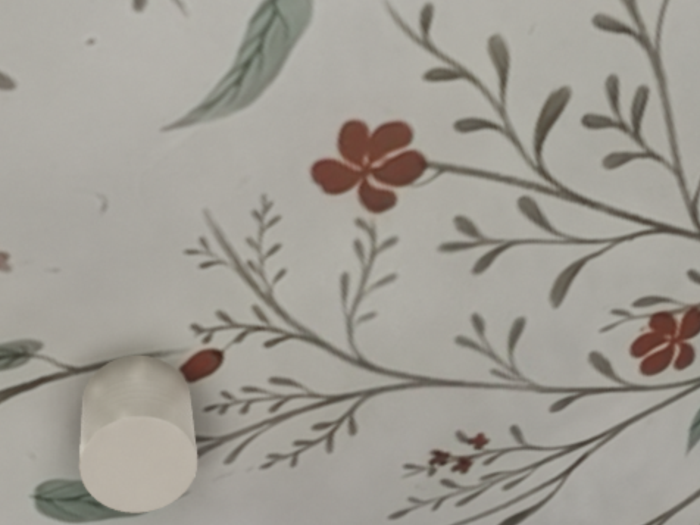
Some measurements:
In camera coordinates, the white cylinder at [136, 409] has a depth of 17.3 cm.
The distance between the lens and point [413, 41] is 17.5 cm.
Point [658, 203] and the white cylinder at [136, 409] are 10.2 cm apart.
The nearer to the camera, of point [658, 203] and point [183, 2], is point [183, 2].
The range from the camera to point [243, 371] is 19.5 cm.
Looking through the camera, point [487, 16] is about 17.6 cm away.
